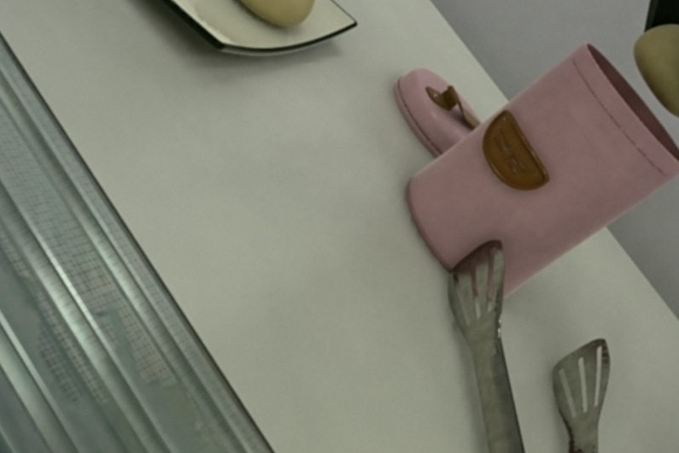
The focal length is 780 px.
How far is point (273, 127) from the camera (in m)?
0.456
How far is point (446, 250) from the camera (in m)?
0.504
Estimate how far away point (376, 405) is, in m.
0.360
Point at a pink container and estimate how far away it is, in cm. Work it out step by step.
Position in the image: (460, 200)
Edge pixels: (491, 116), (586, 240)
Size in the image = sqrt((586 - 491)^2 + (240 - 116)^2) = 156 px
True size: about 10.0 cm
Distance = focal length * true size / size in the image = 780 * 10.0 / 156 = 50.0 cm
